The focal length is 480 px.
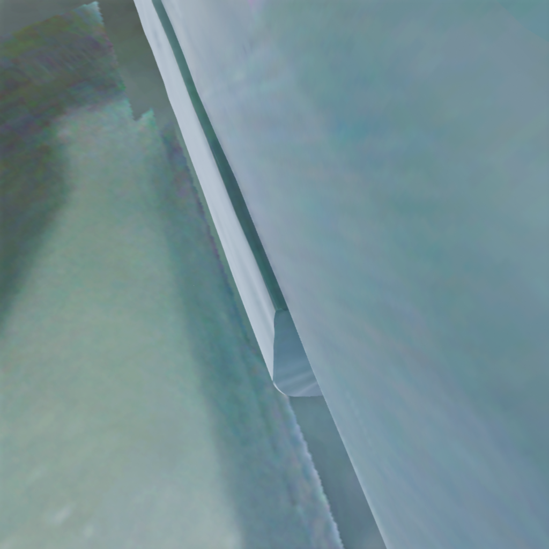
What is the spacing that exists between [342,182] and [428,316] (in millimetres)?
40

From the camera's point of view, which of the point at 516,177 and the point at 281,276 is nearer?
the point at 516,177

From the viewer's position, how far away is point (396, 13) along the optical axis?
9.6 cm

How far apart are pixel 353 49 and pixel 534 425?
0.082 meters

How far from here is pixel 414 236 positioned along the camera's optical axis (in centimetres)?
9.4

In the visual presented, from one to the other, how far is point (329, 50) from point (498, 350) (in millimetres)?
77

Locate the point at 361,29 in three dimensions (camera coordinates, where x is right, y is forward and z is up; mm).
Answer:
(19, 103, 52)

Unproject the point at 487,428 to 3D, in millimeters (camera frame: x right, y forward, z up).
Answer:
(37, 84, -27)

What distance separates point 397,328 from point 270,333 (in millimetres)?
124

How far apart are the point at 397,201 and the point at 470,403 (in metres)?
0.041

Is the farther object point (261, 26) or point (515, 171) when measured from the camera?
point (261, 26)

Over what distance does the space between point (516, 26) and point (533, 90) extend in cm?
1.2

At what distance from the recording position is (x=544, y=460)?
7.4cm

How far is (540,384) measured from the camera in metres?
0.073

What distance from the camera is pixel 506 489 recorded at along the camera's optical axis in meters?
0.083

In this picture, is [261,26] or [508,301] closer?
[508,301]

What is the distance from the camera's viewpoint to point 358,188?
4.27 inches

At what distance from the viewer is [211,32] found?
0.199 m

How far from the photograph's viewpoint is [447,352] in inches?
3.54

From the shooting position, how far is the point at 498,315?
0.258 ft

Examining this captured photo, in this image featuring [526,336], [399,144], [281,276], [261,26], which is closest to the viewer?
[526,336]

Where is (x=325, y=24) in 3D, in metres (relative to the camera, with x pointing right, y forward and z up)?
(0.012, 0.113, 0.059)

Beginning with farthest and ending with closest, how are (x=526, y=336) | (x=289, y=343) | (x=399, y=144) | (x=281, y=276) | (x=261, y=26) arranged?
(x=289, y=343), (x=281, y=276), (x=261, y=26), (x=399, y=144), (x=526, y=336)
